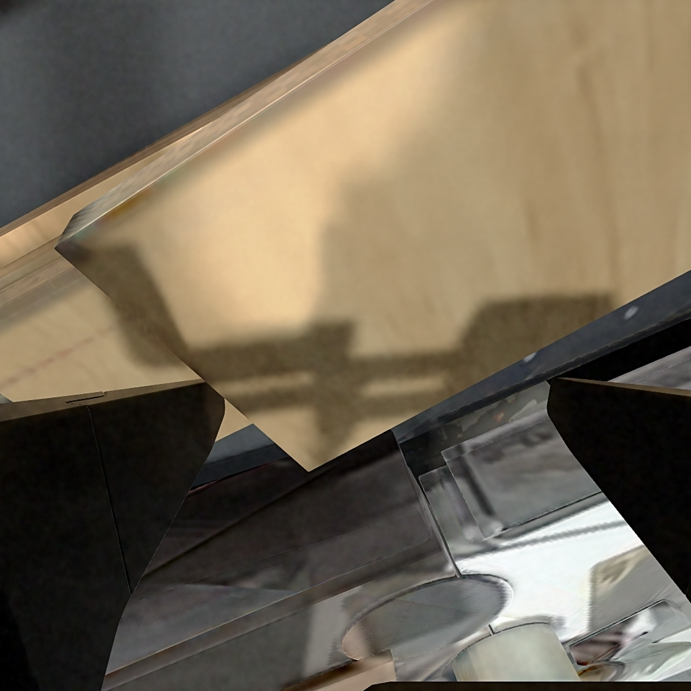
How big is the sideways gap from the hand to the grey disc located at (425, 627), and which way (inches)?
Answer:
Approximately 1.8in right.
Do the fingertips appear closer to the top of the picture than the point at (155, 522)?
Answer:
Yes.
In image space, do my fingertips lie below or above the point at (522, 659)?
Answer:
In the 2D image, the fingertips are above the point at (522, 659).
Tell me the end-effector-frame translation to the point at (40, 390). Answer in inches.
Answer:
You'd move 4.6in left, 0.6in down and 1.2in forward.
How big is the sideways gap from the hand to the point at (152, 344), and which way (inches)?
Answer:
Approximately 3.1in left.
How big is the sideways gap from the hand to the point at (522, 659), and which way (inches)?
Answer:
Approximately 5.2in right.
